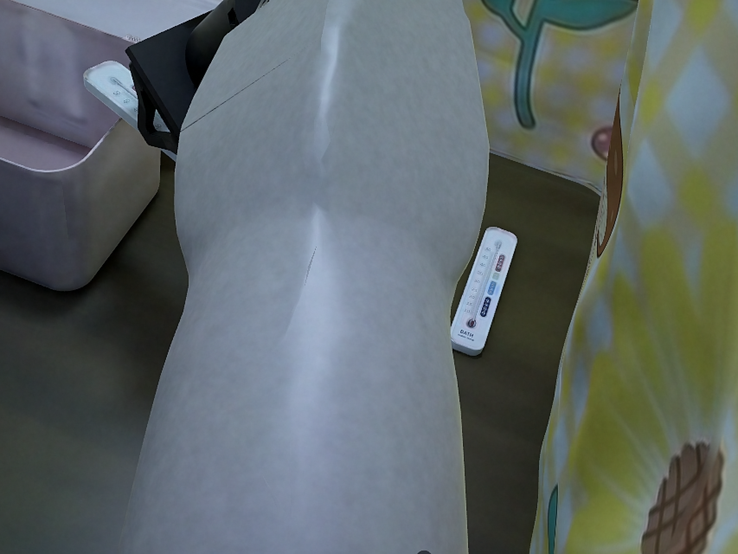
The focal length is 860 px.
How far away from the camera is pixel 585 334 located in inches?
14.84

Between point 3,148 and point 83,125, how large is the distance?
0.07 metres

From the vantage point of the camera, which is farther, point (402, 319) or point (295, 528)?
point (402, 319)

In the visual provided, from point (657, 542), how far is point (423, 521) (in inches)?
4.27

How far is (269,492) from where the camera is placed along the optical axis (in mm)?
221

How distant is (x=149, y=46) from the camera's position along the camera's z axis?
1.493 ft

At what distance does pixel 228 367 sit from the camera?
244mm

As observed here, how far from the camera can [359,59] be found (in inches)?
11.37

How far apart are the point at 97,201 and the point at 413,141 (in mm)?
380

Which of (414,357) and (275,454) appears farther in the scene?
(414,357)

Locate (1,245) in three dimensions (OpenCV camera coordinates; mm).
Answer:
(-272, -23, 629)

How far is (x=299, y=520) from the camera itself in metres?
0.22

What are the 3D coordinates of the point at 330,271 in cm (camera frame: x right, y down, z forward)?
(-1.2, -0.2, 25.9)

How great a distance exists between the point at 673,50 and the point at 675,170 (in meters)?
0.04

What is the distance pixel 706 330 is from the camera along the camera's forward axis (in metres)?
0.28

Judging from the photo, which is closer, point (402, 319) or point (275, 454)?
point (275, 454)

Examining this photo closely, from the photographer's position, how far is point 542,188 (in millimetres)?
839
